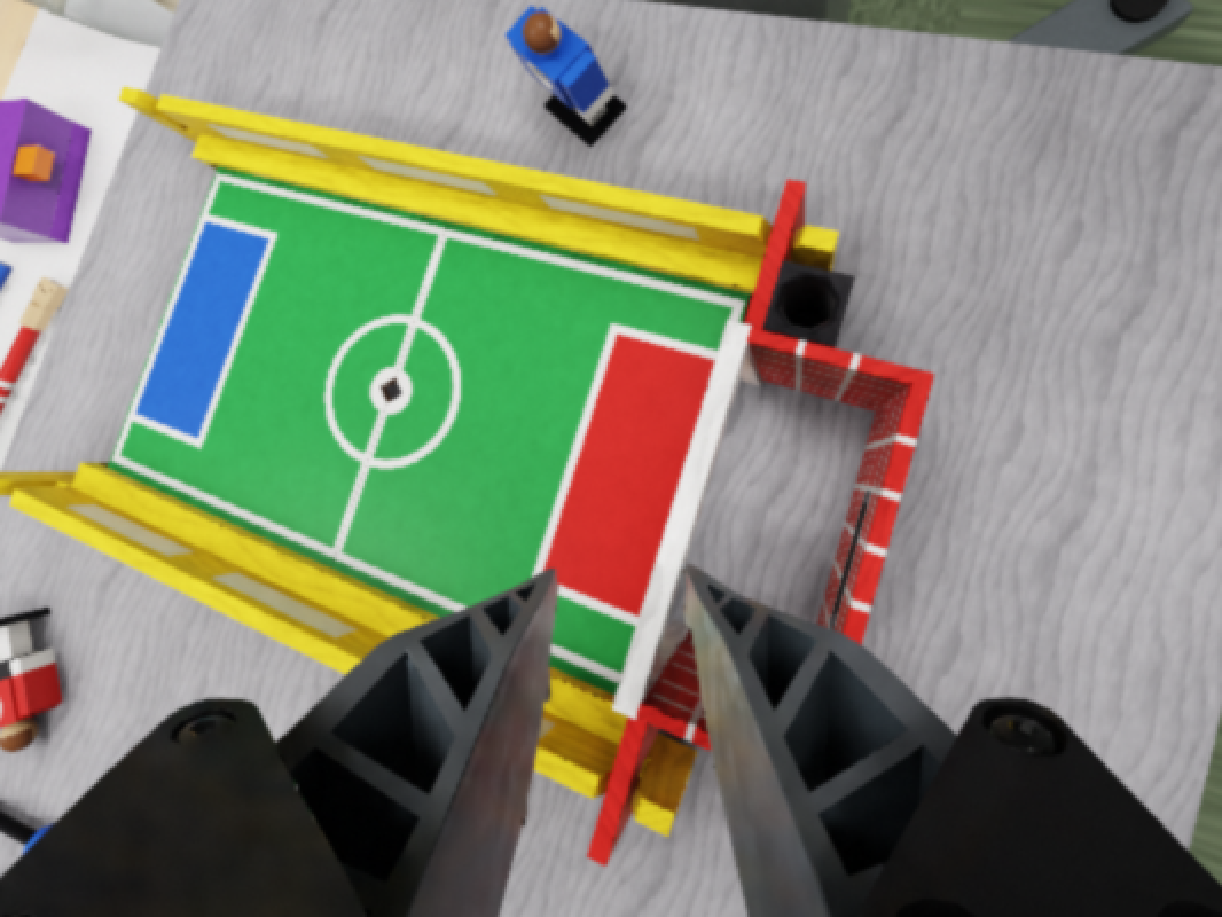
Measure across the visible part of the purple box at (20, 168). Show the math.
True size ≈ 10.8 cm
Edge pixels: (4, 240), (36, 103)
Size in the image = √((36 − 4)² + (240 − 103)²) = 141 px
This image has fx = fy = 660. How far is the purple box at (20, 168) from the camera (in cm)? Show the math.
Distance = focal length × true size ÷ size in the image = 660 × 10.8 ÷ 141 = 50.6 cm
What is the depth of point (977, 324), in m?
0.204
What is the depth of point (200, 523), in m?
0.243
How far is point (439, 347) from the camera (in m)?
0.239
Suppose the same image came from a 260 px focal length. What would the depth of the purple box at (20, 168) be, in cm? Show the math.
Distance = focal length × true size ÷ size in the image = 260 × 10.8 ÷ 141 = 19.9 cm
